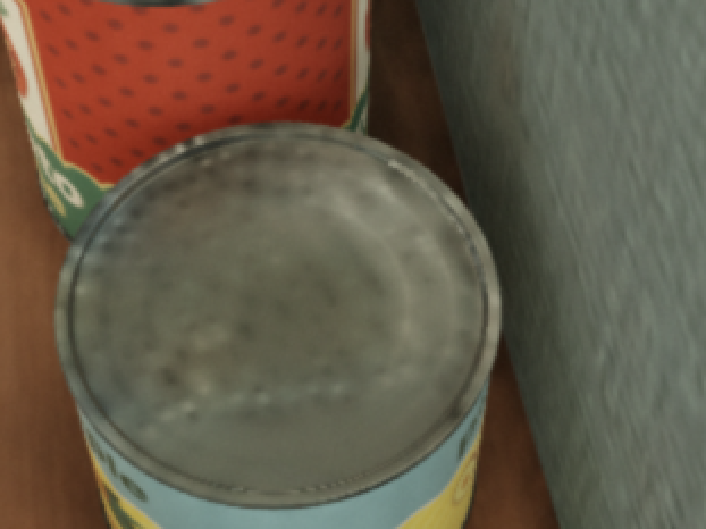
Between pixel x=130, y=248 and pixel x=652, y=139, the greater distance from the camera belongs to pixel x=130, y=248.
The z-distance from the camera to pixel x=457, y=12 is 31.6 centimetres.
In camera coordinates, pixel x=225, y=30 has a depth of 25.2 centimetres.
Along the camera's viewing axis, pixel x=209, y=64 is 25.7 centimetres out.
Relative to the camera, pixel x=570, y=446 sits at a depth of 27.5 centimetres.
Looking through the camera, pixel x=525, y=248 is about 28.7 centimetres away.
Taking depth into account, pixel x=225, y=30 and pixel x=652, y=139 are 7.4 centimetres apart.
